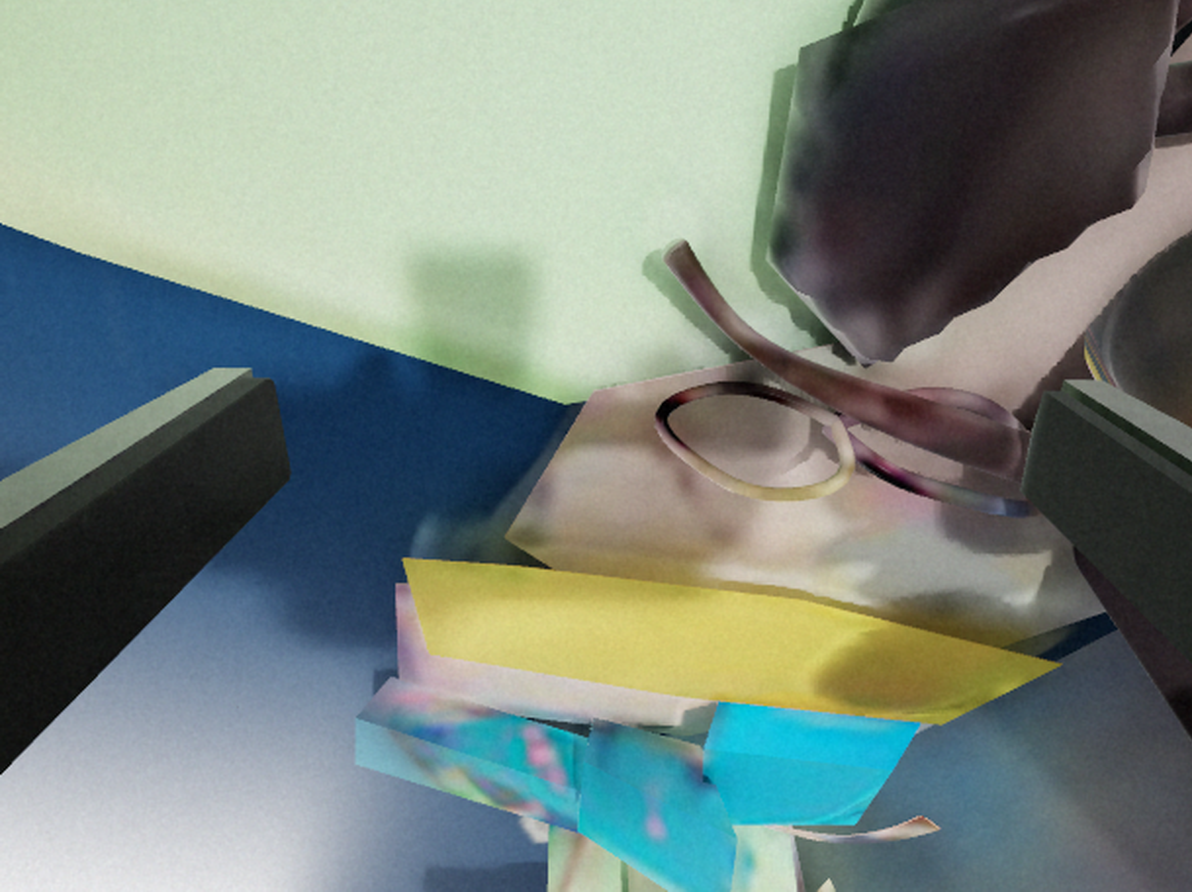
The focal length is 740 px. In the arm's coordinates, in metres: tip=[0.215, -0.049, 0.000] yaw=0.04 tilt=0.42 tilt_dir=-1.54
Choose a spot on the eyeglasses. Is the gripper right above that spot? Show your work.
Eyeglasses: pixel (997, 437)
Spot straight below the gripper: (655, 108)
Gap right in the picture ≈ 0.087 m
Gap up in the picture ≈ -0.077 m
Picture right, in the arm's axes = (cos(yaw), sin(yaw)) = (cos(0.04), sin(0.04)) = (0.999, 0.040)
Picture up, in the arm's axes = (-sin(yaw), cos(yaw)) = (-0.040, 0.999)
Move = gap right × picture right + gap up × picture up = 0.087 × (0.999, 0.040) + (-0.077) × (-0.040, 0.999) = (0.090, -0.073) m
Target = tip + move = (0.215, -0.049) + (0.090, -0.073) = (0.305, -0.122) m
Distance to move = √(0.090² + (-0.073)²) = 0.116 m
Lined up (within 0.02 m)? 0.116 ≥ 0.02, so no
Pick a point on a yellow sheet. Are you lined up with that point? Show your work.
Yellow sheet: pixel (877, 671)
Spot straight below the gripper: (655, 108)
Gap right in the picture ≈ 0.091 m
Gap up in the picture ≈ -0.213 m
Picture right, in the arm's axes = (cos(yaw), sin(yaw)) = (cos(0.04), sin(0.04)) = (0.999, 0.040)
Picture up, in the arm's axes = (-sin(yaw), cos(yaw)) = (-0.040, 0.999)
Move = gap right × picture right + gap up × picture up = 0.091 × (0.999, 0.040) + (-0.213) × (-0.040, 0.999) = (0.099, -0.209) m
Target = tip + move = (0.215, -0.049) + (0.099, -0.209) = (0.314, -0.258) m
Distance to move = √(0.099² + (-0.209)²) = 0.231 m
Lined up (within 0.02 m)? 0.231 ≥ 0.02, so no
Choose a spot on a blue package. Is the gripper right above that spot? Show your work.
Blue package: pixel (531, 785)
Spot straight below the gripper: (655, 108)
Gap right in the picture ≈ -0.048 m
Gap up in the picture ≈ -0.289 m
Picture right, in the arm's axes = (cos(yaw), sin(yaw)) = (cos(0.04), sin(0.04)) = (0.999, 0.040)
Picture up, in the arm's axes = (-sin(yaw), cos(yaw)) = (-0.040, 0.999)
Move = gap right × picture right + gap up × picture up = -0.048 × (0.999, 0.040) + (-0.289) × (-0.040, 0.999) = (-0.036, -0.291) m
Target = tip + move = (0.215, -0.049) + (-0.036, -0.291) = (0.179, -0.340) m
Distance to move = √((-0.036)² + (-0.291)²) = 0.293 m
Lined up (within 0.02 m)? 0.293 ≥ 0.02, so no
